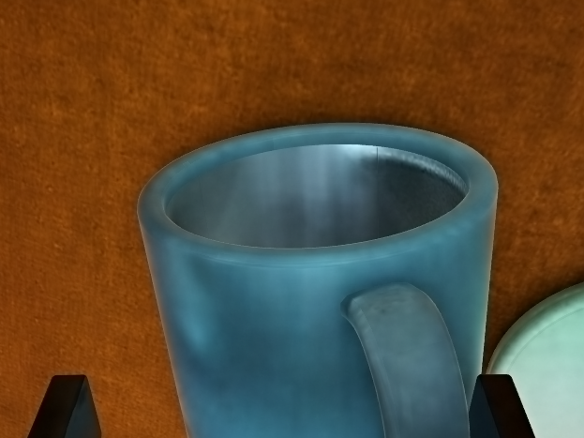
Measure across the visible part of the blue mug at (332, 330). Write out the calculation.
Real size ≈ 7.3 cm
Opposite edges: (163, 330), (485, 330)
Size in the image = 485 - 163 = 322 px
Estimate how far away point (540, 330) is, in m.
0.196
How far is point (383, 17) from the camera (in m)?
0.168
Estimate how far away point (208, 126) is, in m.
0.191
